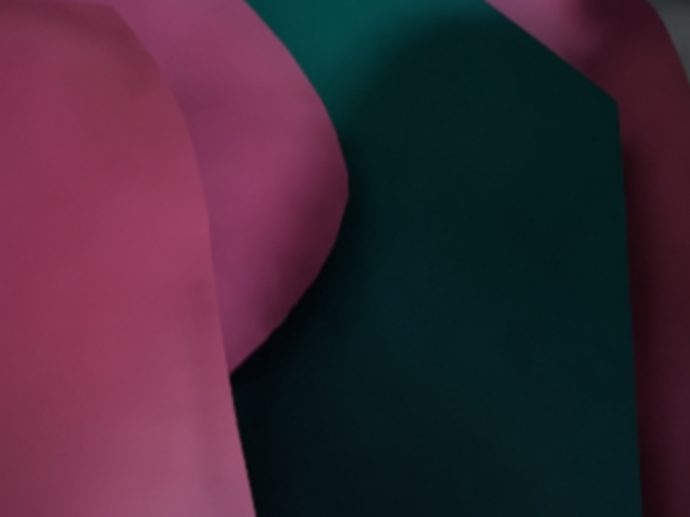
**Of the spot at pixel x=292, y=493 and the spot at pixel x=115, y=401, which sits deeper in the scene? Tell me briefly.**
The farther one is the spot at pixel x=292, y=493.

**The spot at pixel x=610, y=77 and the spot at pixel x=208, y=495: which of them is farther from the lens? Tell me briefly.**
The spot at pixel x=610, y=77 is the farther one.

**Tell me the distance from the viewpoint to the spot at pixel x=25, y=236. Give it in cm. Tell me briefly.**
I'd say 9.4 cm.

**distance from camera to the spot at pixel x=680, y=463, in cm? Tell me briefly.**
Somewhere near 13.6 cm.

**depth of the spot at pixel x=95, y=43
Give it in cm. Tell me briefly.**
It's roughly 11.1 cm from the lens.

